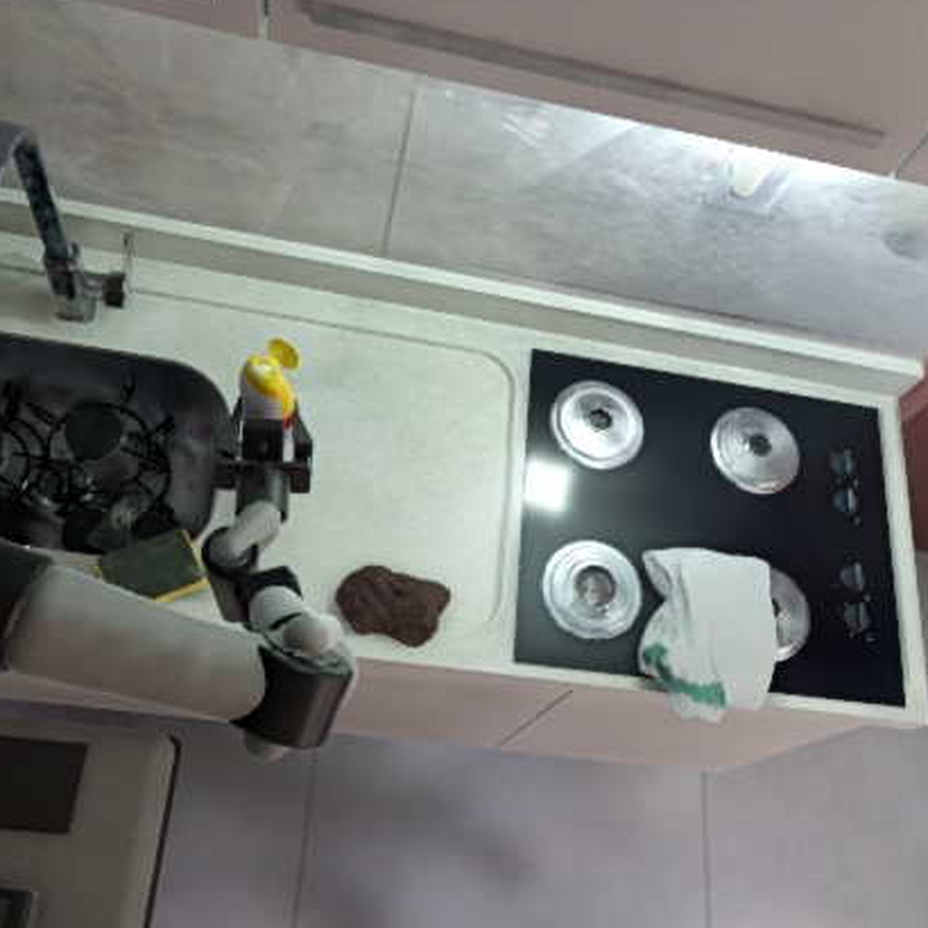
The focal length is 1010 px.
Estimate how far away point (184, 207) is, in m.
1.335
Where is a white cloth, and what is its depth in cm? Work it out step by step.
Position in the image: (700, 641)
Opposite edges: (705, 719), (713, 552)
Size in pixels = √((713 - 705)² + (719 - 552)²) = 167 px
Actual size ≈ 22.9 cm
Distance = focal length × actual size / size in pixels = 1010 × 22.9 / 167 = 138.5 cm
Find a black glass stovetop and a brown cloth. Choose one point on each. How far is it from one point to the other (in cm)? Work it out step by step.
Black glass stovetop: at (815, 456), depth ≈ 153.3 cm
Brown cloth: at (367, 598), depth ≈ 128.4 cm
Difference in the image plane ≈ 67.4 cm
Depth difference = 153.3 - 128.4 = 24.9 cm
Straight-line distance = √(difference in the image plane² + depth difference²) = √(67.4² + 24.9²) = 71.9 cm
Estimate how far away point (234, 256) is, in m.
1.393
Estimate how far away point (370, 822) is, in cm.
198.2
